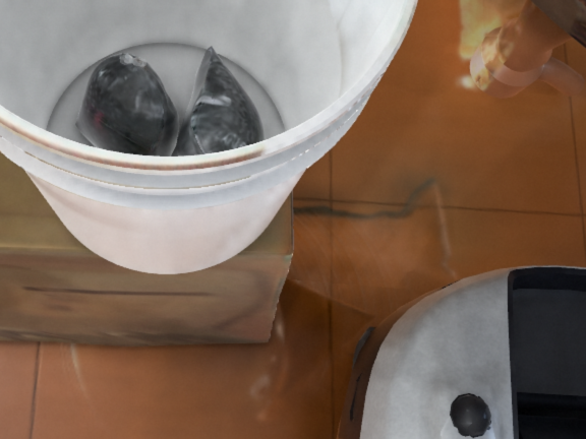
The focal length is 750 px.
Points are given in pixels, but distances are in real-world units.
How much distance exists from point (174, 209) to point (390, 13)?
182 millimetres

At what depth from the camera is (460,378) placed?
0.863 meters

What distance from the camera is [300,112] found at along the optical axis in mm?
739

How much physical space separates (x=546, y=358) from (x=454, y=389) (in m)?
0.240

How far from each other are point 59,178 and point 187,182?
0.089 metres

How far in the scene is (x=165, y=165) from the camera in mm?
384

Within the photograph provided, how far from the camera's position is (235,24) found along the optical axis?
75.5cm

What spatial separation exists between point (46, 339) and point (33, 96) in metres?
0.526

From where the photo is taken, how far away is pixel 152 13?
0.758 metres

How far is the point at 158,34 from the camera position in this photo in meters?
0.795

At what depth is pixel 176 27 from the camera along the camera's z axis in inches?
30.95

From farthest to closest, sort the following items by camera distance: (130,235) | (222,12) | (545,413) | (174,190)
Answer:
(545,413), (222,12), (130,235), (174,190)

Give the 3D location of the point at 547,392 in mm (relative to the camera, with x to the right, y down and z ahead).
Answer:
(342, 233, 1019)

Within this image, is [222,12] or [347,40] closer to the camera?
[347,40]

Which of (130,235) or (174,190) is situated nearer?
(174,190)

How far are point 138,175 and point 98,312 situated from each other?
1.976 feet

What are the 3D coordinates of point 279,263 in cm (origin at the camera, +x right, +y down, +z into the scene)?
(-1.5, 4.7, 80.0)

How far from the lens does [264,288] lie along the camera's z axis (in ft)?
2.969

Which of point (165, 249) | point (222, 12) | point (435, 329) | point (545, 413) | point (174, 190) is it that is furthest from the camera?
point (545, 413)

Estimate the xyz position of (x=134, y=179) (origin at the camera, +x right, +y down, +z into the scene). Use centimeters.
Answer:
(-8.8, -2.2, 41.1)

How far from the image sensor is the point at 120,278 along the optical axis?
85.4 cm

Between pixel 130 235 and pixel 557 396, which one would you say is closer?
pixel 130 235

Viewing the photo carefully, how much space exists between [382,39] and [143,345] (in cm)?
79.6
